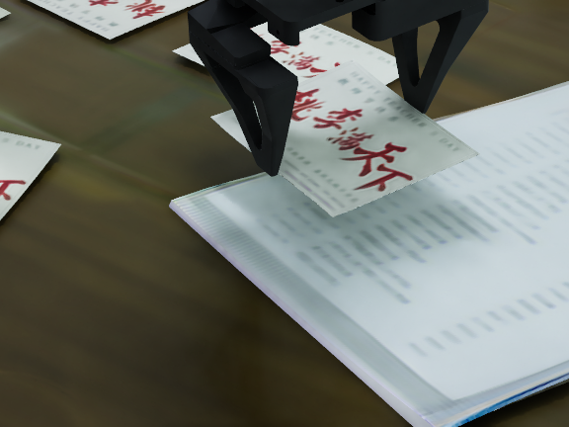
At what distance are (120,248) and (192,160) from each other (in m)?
0.095

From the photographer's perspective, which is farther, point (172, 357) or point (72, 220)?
point (72, 220)

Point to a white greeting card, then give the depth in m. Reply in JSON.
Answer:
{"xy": [360, 132], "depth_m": 1.130}

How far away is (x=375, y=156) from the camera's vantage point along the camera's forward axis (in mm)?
1112

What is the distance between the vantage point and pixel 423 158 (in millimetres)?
1109

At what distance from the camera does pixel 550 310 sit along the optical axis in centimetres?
107.1

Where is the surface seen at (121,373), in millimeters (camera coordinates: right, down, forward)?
(-74, 72, 1013)

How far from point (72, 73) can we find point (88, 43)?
0.123 feet

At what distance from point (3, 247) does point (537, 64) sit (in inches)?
14.26

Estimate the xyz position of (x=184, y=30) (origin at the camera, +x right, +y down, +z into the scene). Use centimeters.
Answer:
(-5.9, -10.7, 130.6)

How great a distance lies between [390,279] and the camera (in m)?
1.086

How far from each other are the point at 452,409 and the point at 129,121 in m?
0.303

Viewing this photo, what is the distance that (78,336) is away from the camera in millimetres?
1035

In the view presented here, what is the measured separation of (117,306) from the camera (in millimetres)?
1058

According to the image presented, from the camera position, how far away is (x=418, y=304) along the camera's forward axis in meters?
1.069

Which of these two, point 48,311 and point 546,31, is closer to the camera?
point 48,311

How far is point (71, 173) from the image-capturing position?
3.806 ft
